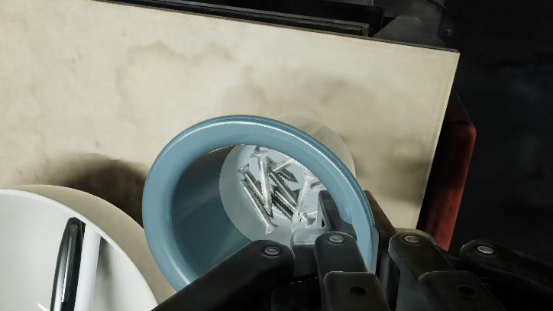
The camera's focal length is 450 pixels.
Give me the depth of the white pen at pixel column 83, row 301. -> around 24.1cm
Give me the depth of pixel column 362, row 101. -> around 19.8cm
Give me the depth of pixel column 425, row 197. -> around 23.1cm
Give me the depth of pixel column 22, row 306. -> around 27.4cm
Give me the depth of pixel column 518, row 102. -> around 103.7cm
